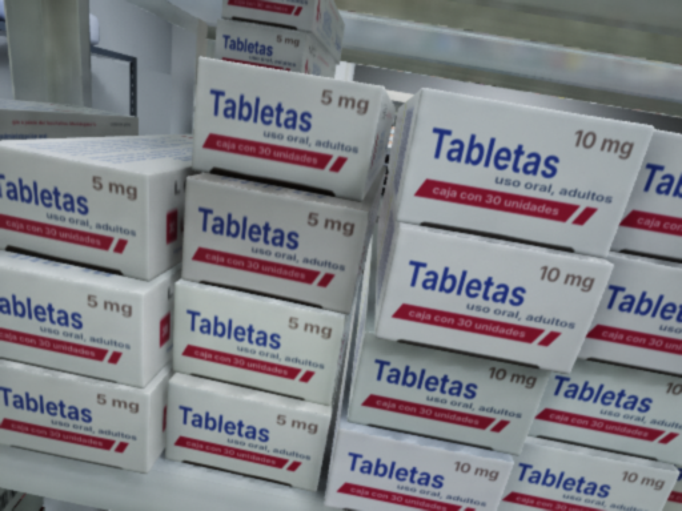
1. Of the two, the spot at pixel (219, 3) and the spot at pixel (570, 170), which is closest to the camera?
The spot at pixel (570, 170).
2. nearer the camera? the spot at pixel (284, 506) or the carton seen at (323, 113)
The carton seen at (323, 113).
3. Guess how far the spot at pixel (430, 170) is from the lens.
80 millimetres.
